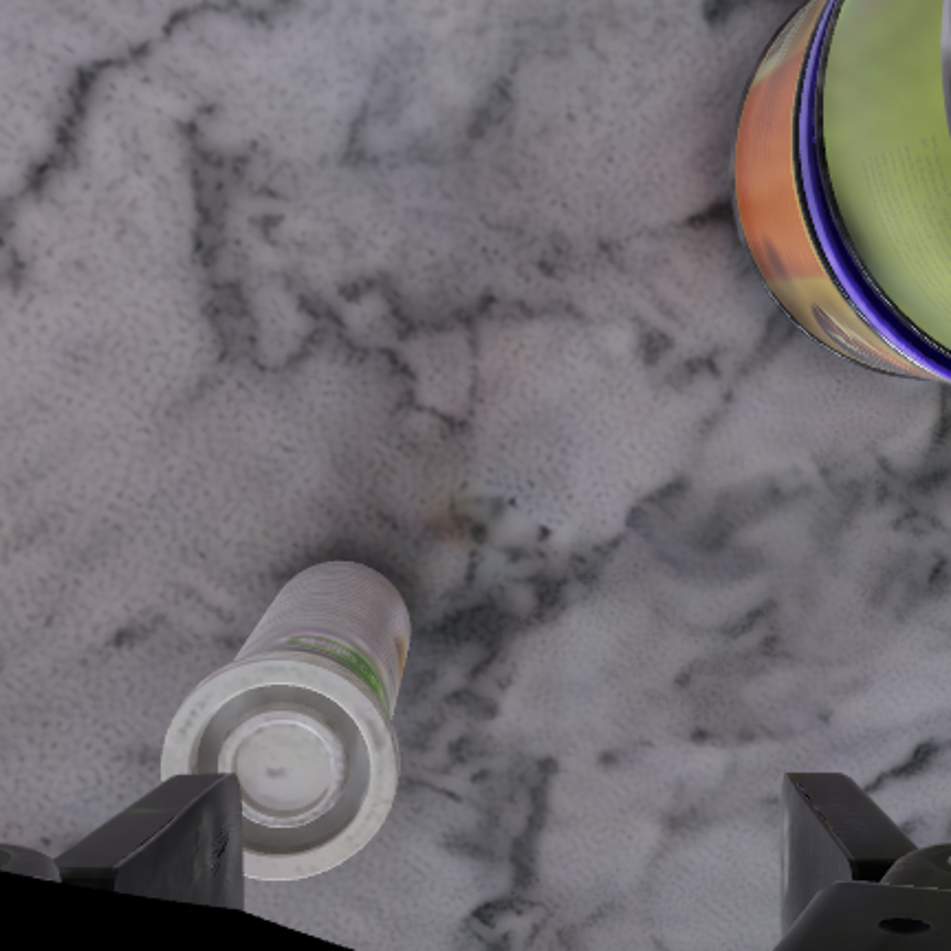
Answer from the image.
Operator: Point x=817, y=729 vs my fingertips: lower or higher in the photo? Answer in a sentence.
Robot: Point x=817, y=729 is higher in the photo.
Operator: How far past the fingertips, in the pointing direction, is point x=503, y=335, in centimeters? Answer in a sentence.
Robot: In the gripper's forward direction, the gap from the tips to point x=503, y=335 measures 14.1 centimeters.
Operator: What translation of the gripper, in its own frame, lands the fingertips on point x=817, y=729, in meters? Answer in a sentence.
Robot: The hand-frame displacement from the fingertips to point x=817, y=729 is 0.058 meters right, 0.014 meters down and 0.156 meters forward.
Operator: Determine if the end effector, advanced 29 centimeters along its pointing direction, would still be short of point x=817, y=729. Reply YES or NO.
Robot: NO
